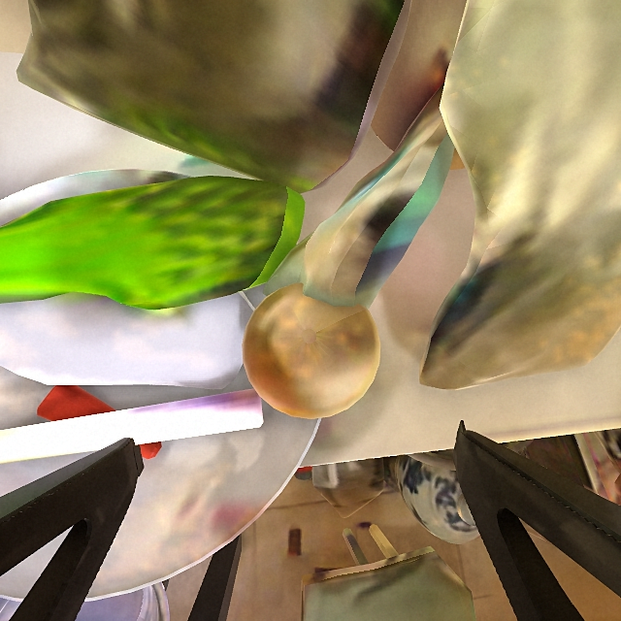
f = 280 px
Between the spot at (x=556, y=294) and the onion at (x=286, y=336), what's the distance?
about 11.4 cm
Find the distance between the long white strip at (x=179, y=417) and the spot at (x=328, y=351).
about 7.9 cm
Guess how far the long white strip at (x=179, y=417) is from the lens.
about 12.9 cm
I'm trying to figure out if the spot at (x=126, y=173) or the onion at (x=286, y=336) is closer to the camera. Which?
the onion at (x=286, y=336)
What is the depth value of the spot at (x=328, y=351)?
about 10.6 cm
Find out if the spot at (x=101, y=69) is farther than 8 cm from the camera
yep
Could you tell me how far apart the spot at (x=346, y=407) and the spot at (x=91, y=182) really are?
about 17.2 cm
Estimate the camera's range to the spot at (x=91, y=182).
about 14.7 cm
